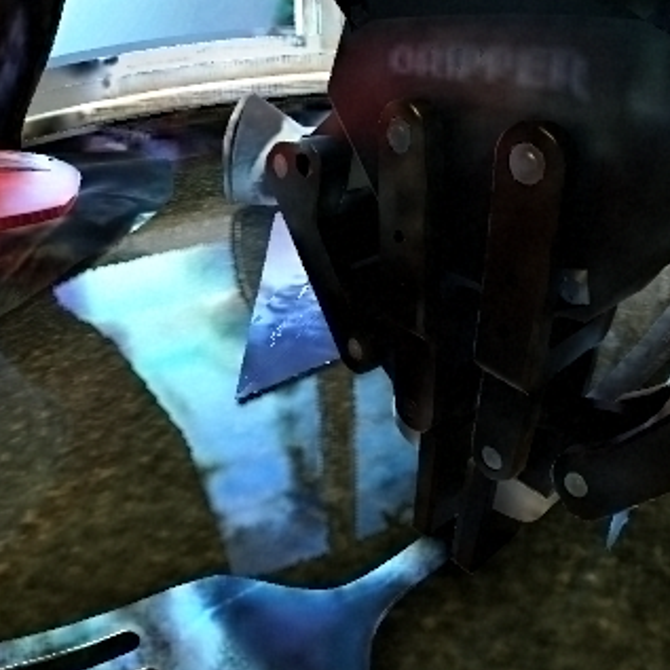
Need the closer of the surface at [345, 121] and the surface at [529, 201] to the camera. surface at [529, 201]
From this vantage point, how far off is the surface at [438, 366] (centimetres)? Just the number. 10.7
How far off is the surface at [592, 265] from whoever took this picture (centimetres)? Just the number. 7.3
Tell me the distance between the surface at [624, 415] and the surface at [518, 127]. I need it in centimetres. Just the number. 5.7
